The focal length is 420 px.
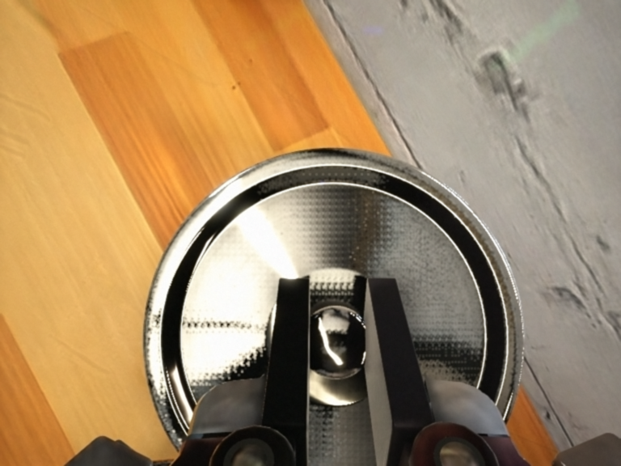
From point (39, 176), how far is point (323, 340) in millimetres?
134

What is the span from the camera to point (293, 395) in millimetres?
69

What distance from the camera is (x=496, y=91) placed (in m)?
0.131

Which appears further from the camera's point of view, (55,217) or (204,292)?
(55,217)

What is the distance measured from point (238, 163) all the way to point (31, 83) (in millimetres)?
86

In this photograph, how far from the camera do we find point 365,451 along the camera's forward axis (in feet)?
0.356

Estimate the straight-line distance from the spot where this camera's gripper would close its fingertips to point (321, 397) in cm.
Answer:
2.5

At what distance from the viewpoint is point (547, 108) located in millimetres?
119

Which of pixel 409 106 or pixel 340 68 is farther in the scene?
pixel 340 68

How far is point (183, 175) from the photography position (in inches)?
6.87

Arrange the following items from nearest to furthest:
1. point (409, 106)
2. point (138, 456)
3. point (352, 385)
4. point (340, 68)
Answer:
point (138, 456) → point (352, 385) → point (409, 106) → point (340, 68)

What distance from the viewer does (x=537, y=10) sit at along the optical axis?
10.8cm

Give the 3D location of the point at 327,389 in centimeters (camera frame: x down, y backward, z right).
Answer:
(4.0, -10.7, 0.4)

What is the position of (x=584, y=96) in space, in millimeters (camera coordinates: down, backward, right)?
(-35, -108, 70)

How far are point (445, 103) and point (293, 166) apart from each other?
7.4cm

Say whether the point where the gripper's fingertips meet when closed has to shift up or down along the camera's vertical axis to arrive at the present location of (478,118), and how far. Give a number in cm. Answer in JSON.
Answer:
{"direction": "up", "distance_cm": 5.7}

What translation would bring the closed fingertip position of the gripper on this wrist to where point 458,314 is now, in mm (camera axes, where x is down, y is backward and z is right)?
(3, -10, 33)

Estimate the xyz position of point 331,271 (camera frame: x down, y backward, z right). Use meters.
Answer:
(0.010, -0.109, 0.005)

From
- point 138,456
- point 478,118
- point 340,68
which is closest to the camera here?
point 138,456

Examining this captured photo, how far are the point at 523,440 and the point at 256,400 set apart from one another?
17.1 cm

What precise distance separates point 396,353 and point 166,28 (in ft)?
0.561

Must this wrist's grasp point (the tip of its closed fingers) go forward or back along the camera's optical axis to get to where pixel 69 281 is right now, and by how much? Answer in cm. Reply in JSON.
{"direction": "forward", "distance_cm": 5.9}

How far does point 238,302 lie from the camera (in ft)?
0.361

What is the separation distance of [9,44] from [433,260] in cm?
18.2

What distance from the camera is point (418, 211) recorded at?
11.3 centimetres

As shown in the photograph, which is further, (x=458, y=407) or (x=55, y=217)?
(x=55, y=217)

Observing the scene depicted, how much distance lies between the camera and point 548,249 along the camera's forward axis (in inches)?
5.61
